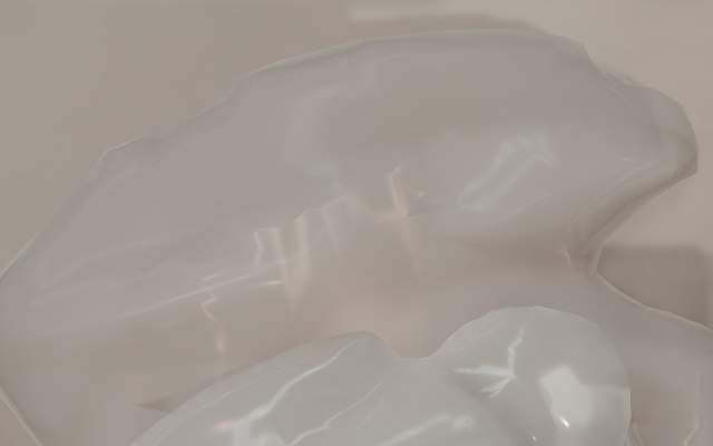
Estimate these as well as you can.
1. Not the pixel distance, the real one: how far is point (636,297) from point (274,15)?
about 3.2 inches
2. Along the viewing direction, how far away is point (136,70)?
about 5.4 inches
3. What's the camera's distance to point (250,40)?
about 5.4 inches
